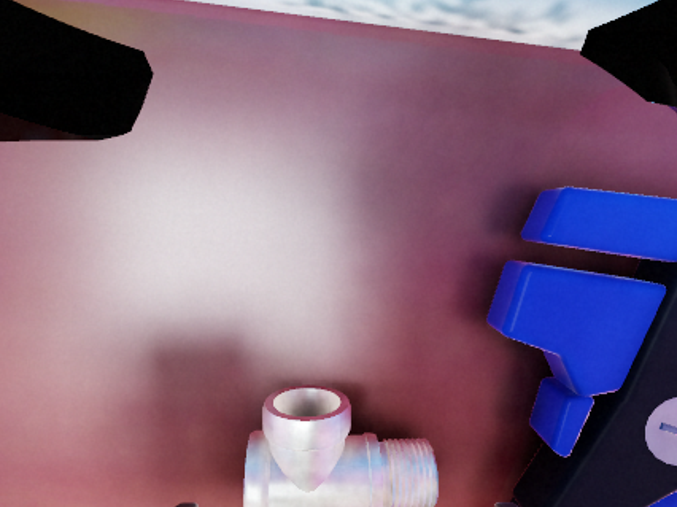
What's the camera depth reading for the silver pipe fitting seen at (x=291, y=458)?
[1] 2.7 inches
[2] 4.6 inches
[2] 4.6 inches
What's the camera depth reading for the surface at (x=479, y=220)?
[1] 5.3 inches
[2] 1.2 inches
[3] 0.6 inches
[4] 2.5 inches
[1] 5.3 inches
What's the camera depth reading for the surface at (x=622, y=348)?
[1] 10.1 inches
[2] 2.2 inches
[3] 1.1 inches
[4] 4.7 inches
[4] 4.7 inches
